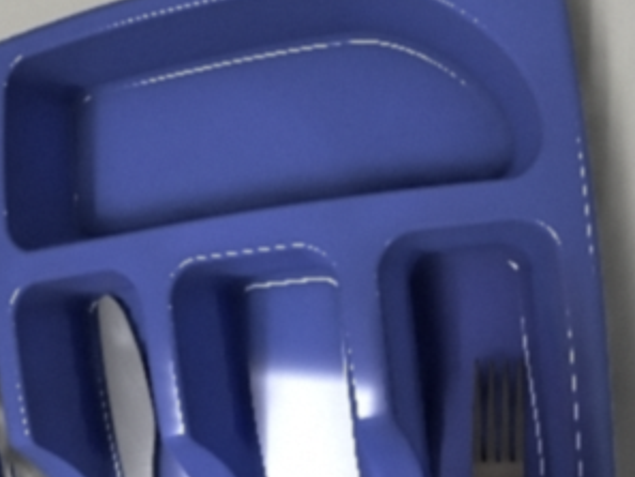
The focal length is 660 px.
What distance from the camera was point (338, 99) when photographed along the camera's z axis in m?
0.25

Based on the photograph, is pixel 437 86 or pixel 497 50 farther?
pixel 437 86

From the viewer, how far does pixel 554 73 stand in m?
0.19

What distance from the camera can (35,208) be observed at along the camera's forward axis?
245 mm

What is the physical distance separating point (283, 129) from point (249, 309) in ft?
0.23

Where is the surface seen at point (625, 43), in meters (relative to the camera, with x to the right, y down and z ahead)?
(0.113, -0.078, 0.223)

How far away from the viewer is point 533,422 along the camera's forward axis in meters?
0.22

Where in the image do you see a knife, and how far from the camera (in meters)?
[135, 433], 0.253 meters

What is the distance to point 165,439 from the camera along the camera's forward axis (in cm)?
20.8

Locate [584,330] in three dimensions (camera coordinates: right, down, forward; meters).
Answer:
(0.078, 0.026, 0.178)

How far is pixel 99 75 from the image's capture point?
259 mm

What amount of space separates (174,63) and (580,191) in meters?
0.17

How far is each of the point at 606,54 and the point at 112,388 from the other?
0.767 ft

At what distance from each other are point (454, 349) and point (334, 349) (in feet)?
0.14

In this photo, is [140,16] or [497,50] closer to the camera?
[497,50]

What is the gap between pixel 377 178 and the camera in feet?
0.79

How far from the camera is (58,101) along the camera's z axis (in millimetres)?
263
